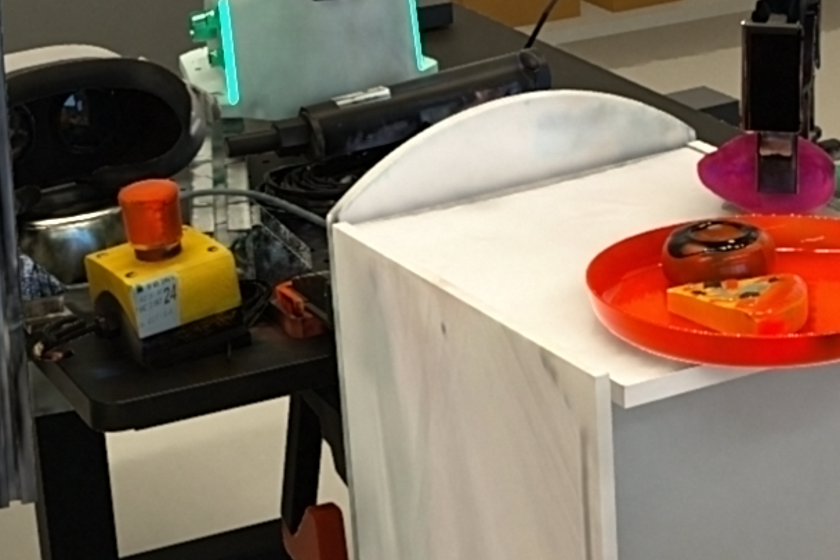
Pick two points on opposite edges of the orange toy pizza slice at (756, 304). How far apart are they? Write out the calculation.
Actual size ≈ 7.3 cm
Edges: (667, 304), (806, 304)
Size in the image = 806 - 667 = 139 px
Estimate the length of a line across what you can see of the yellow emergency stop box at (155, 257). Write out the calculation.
Actual size ≈ 11.5 cm
Edges: (139, 182), (179, 363)
Size in the image = √((179 - 139)² + (363 - 182)²) = 185 px
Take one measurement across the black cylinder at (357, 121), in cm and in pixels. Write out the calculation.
Actual size ≈ 24.6 cm
Edges: (226, 157), (549, 69)
Size in the image = √((549 - 226)² + (157 - 69)²) = 335 px
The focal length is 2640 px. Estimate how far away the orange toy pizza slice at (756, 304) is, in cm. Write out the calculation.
Distance from the camera = focal length · actual size / size in the image = 2640 · 7.3 / 139 = 138.6 cm
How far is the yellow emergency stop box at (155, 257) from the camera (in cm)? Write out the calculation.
Distance from the camera = focal length · actual size / size in the image = 2640 · 11.5 / 185 = 164.1 cm
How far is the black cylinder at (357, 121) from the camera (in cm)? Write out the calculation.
Distance from the camera = focal length · actual size / size in the image = 2640 · 24.6 / 335 = 193.9 cm
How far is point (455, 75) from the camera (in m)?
1.897
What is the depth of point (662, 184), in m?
1.561
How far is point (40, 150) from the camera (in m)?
1.828
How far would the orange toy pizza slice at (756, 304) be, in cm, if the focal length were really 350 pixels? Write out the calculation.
Distance from the camera = focal length · actual size / size in the image = 350 · 7.3 / 139 = 18.4 cm
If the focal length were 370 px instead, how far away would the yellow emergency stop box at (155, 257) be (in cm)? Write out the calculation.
Distance from the camera = focal length · actual size / size in the image = 370 · 11.5 / 185 = 23.0 cm
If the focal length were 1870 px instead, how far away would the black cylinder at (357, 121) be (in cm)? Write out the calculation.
Distance from the camera = focal length · actual size / size in the image = 1870 · 24.6 / 335 = 137.3 cm
